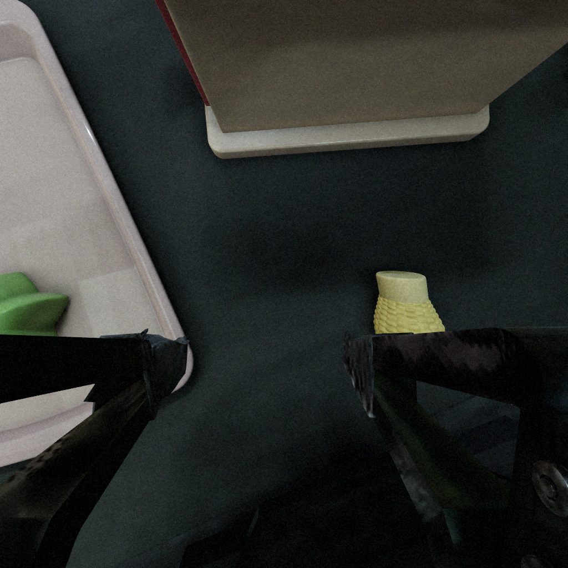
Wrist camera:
Estimate the gripper-frame move that brings the fingertips to the point at 29,109.
[A] left by 130 millimeters, then up by 106 millimeters, then forward by 72 millimeters
[B] left by 130 millimeters, then down by 106 millimeters, then forward by 72 millimeters
[C] right by 130 millimeters, then down by 106 millimeters, then forward by 72 millimeters
[D] right by 130 millimeters, then up by 106 millimeters, then forward by 72 millimeters
[A] left by 130 millimeters, then up by 106 millimeters, then forward by 72 millimeters

Estimate the gripper-frame move that brings the fingertips to the point at 361,85.
[A] right by 38 millimeters, then up by 100 millimeters, then forward by 28 millimeters
[B] left by 38 millimeters, then down by 100 millimeters, then forward by 28 millimeters
[C] right by 38 millimeters, then down by 100 millimeters, then forward by 28 millimeters
[D] left by 38 millimeters, then up by 100 millimeters, then forward by 28 millimeters
[A] right by 38 millimeters, then up by 100 millimeters, then forward by 28 millimeters

Estimate the gripper-frame move that brings the fingertips to the point at 543,51.
[A] left by 101 millimeters, then up by 107 millimeters, then forward by 17 millimeters
[B] right by 101 millimeters, then down by 107 millimeters, then forward by 17 millimeters
[C] right by 101 millimeters, then up by 107 millimeters, then forward by 17 millimeters
[D] left by 101 millimeters, then down by 107 millimeters, then forward by 17 millimeters
[C] right by 101 millimeters, then up by 107 millimeters, then forward by 17 millimeters

